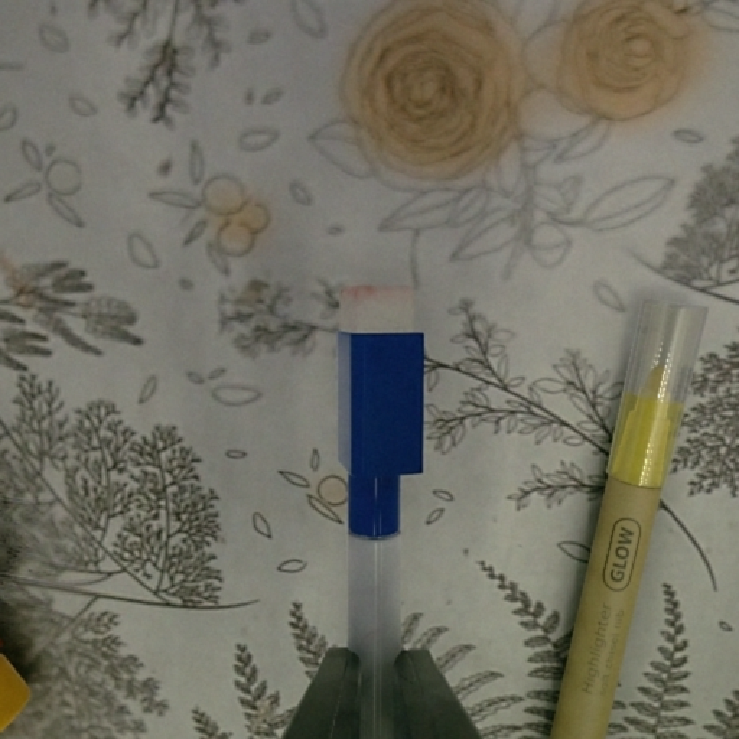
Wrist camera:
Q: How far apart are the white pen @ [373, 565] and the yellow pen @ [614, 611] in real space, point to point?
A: 0.068 m
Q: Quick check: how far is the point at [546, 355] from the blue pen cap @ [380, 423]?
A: 0.062 m
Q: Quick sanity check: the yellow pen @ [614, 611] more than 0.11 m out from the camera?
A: yes
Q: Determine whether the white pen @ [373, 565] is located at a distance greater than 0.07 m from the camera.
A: yes
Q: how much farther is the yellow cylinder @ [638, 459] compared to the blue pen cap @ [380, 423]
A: 0.037 m
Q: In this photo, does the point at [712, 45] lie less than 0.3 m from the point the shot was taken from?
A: yes
